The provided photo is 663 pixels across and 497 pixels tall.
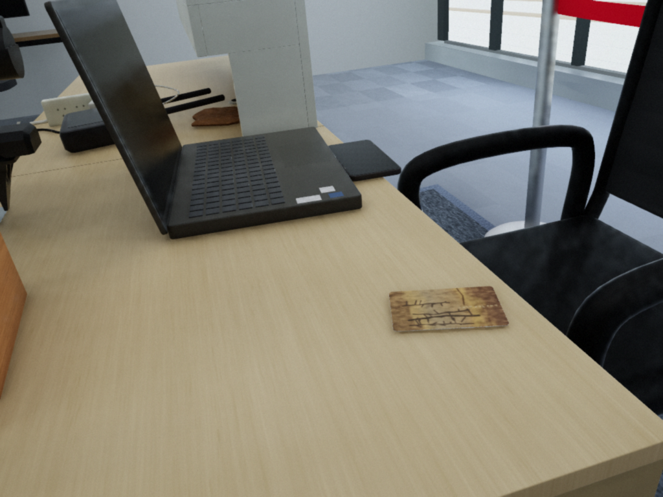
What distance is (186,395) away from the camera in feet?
1.15

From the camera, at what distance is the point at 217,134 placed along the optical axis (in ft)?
3.12

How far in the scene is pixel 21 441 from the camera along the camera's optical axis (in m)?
0.33

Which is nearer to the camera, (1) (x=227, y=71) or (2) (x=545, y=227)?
(2) (x=545, y=227)

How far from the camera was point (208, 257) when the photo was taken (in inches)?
20.71

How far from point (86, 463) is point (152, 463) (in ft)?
0.14

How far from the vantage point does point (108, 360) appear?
1.286 feet

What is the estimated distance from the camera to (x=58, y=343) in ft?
1.37

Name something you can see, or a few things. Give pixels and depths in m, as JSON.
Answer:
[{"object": "flat brown scrap", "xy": [231, 117], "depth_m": 1.020}, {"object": "brown card", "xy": [474, 300], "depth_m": 0.414}]

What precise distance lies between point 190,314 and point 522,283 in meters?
0.61

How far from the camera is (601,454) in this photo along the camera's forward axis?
282 millimetres

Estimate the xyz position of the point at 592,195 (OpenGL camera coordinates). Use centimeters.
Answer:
(53.2, 10.9, -105.7)

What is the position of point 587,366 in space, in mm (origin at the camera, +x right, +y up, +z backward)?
(168, -78, -341)

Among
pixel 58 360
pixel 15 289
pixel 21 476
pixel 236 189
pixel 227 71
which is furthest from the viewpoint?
pixel 227 71

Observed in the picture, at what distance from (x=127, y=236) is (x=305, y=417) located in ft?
1.18

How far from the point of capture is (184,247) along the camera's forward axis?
550mm

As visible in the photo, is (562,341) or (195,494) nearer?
(195,494)

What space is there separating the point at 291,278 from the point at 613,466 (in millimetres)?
285
